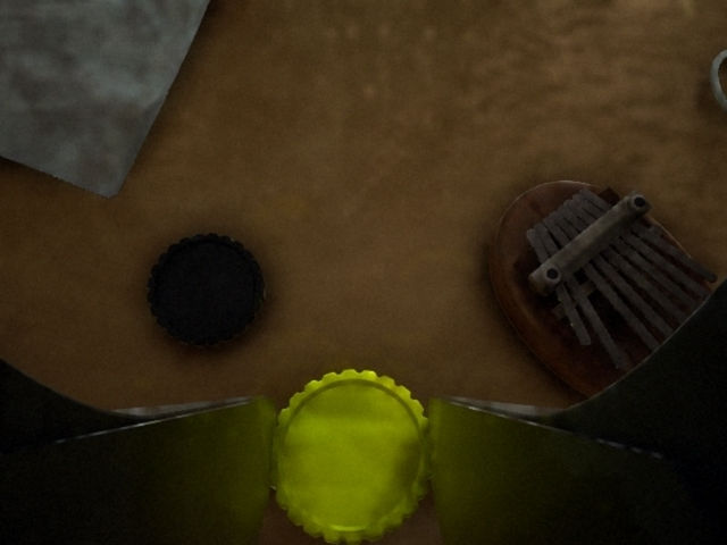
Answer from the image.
A gripper closing on the small black cap at <224, 291> needs an opening of about 32 millimeters.
Between the yellow disc at <327, 459> and the bent wire at <715, 68>, the one that lies farther from the camera is the bent wire.
